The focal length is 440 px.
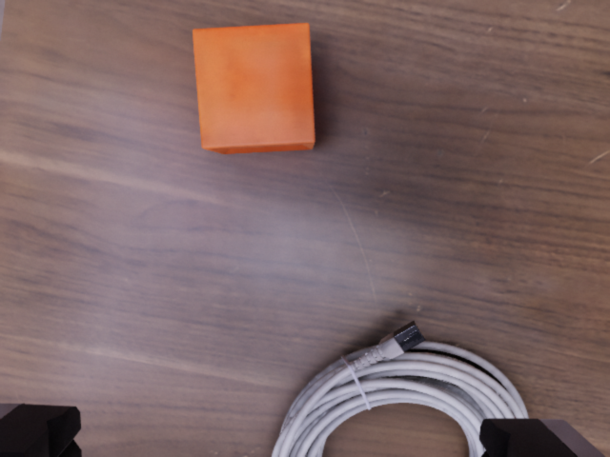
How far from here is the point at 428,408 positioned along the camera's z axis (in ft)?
0.91

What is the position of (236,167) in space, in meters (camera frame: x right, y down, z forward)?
(-0.040, -0.036, 0.258)

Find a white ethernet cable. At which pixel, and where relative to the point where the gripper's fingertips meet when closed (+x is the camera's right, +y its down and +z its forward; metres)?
[334,402], offset (0.022, 0.058, 0.166)

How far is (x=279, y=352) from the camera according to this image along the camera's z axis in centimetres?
27.2

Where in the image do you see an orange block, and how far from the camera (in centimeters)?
(262, 68), 20.1 centimeters

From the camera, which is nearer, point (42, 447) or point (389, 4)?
point (42, 447)

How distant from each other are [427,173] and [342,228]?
0.06 metres

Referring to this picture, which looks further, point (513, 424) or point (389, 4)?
point (389, 4)

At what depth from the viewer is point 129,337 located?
0.887 feet

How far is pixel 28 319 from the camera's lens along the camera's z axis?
269mm

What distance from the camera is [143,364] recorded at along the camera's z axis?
0.27 meters

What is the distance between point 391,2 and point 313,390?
0.23 meters

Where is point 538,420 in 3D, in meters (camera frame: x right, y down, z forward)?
(0.044, 0.036, 0.083)

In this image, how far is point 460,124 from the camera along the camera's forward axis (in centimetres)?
25.5

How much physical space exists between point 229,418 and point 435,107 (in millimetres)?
228

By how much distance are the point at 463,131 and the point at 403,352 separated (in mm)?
132

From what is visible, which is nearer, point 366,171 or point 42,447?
point 42,447

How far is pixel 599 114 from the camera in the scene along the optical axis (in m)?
0.26

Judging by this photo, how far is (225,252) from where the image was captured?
0.26 metres
